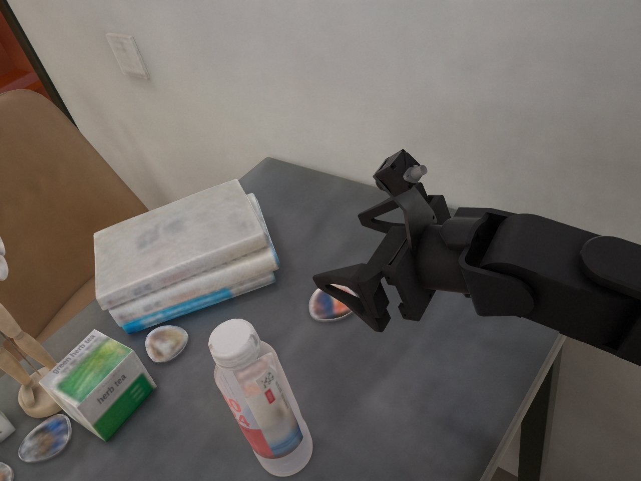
(1) depth from camera for the spot at (79,129)
I need it in millimetres.
Solution: approximately 1543 mm
(2) is the small cream oval trinket at (171,344) closer than 1000 mm to the camera
Write 1 for yes and 0 for no.
Solution: 1
(3) If you stretched a string from the white book at (134,267) straight to the spot at (624,326), how long would it be, in millimetres?
Solution: approximately 581 mm
(4) Estimate, in the real 3D scene, the distance from the small cream oval trinket at (171,344) to the spot at (356,78). I need it in millimetres.
Solution: approximately 448 mm
(5) how far between the spot at (79,129) and the translucent bottle at (264,383)
I need it in millimetres.
Solution: approximately 1312 mm
(6) Would you say the translucent bottle at (264,383) is behind the spot at (356,78), depth-wise, from the camera's view? Write 1 for yes and 0 for no.
Solution: 0
(7) Give me the range from the camera to the white book at (134,267). I need it in millimetres.
Solution: approximately 745 mm
